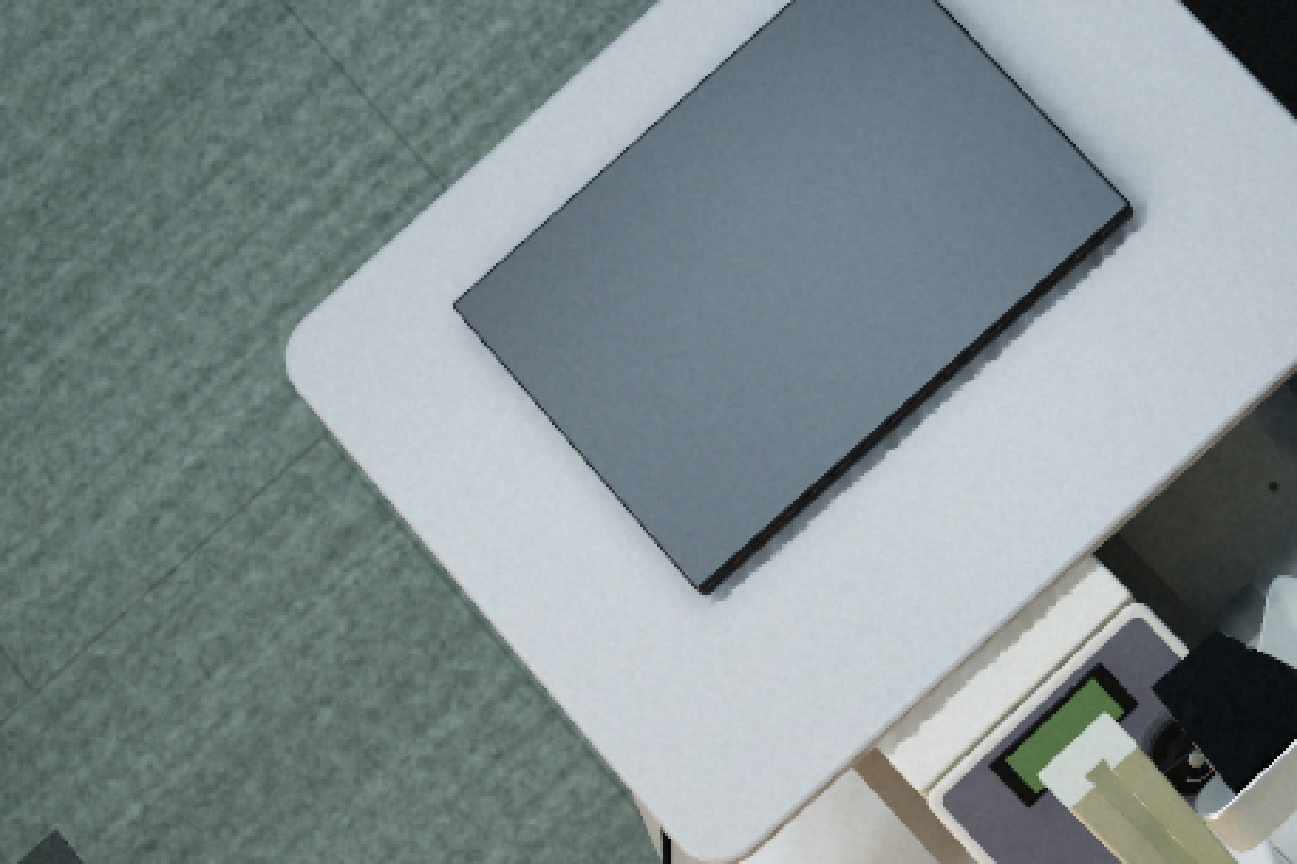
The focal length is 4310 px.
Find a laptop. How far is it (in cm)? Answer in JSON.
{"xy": [901, 148], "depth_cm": 240.4}
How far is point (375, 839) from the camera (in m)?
3.263
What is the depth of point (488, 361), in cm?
245.2
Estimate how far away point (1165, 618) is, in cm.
246.2
